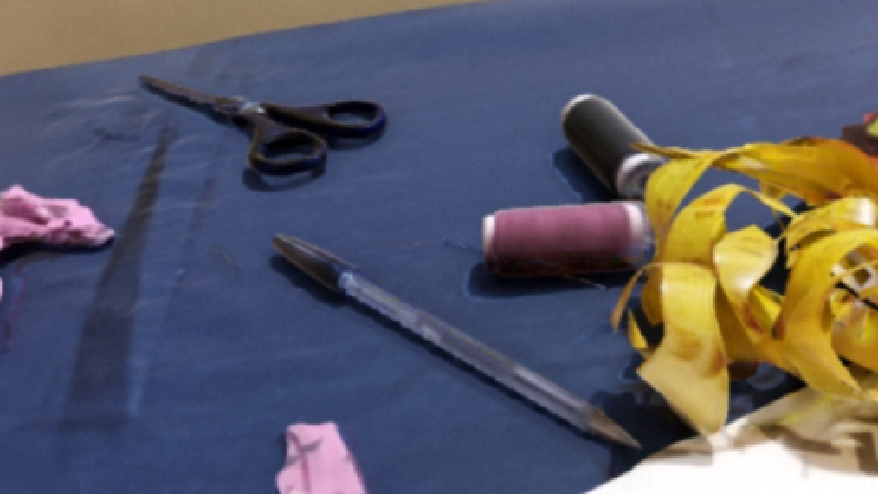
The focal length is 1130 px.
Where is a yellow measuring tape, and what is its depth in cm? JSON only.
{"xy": [693, 357], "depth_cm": 29.5}
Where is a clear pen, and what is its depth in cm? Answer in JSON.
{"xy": [361, 288], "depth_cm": 38.3}
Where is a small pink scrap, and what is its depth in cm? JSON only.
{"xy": [309, 489], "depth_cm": 32.0}
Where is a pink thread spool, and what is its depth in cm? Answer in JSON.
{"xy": [629, 248], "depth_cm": 36.7}
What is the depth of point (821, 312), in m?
0.297
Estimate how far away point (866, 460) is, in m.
0.290
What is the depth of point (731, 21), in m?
0.508
